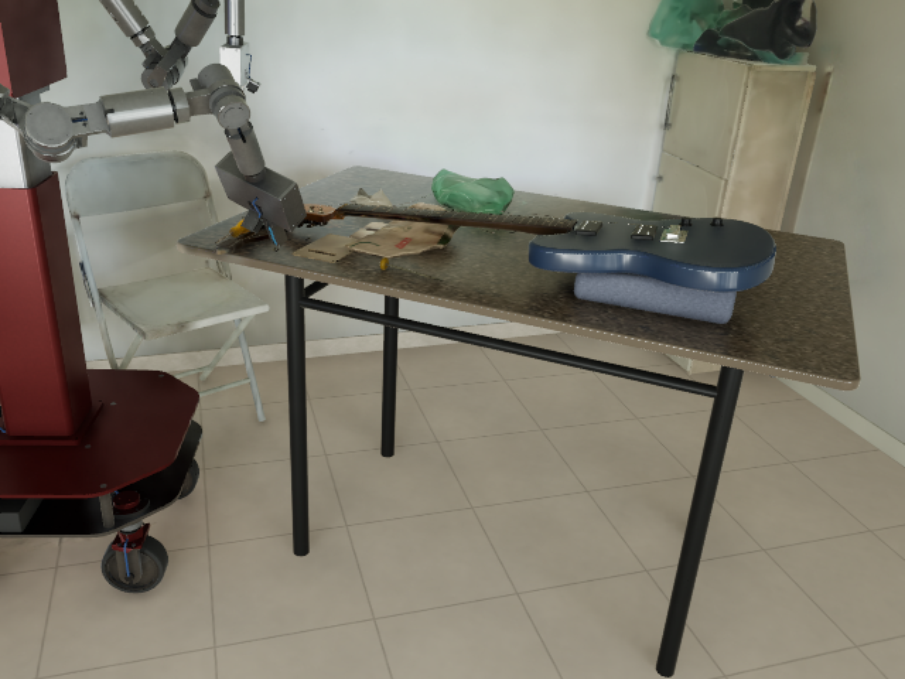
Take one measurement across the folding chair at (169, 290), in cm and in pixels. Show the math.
Physical size: about 38.4 cm
Edge pixels: (96, 314), (230, 271)
Apparent size = sqrt((230 - 96)^2 + (314 - 271)^2) = 141 px
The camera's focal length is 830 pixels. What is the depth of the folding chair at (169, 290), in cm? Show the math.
Distance from the camera = focal length * physical size / apparent size = 830 * 38.4 / 141 = 226.0 cm
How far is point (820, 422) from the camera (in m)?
2.62
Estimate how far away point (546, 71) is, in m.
2.69
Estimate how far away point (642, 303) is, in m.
1.35
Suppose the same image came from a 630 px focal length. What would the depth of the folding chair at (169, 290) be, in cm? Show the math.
Distance from the camera = focal length * physical size / apparent size = 630 * 38.4 / 141 = 171.6 cm
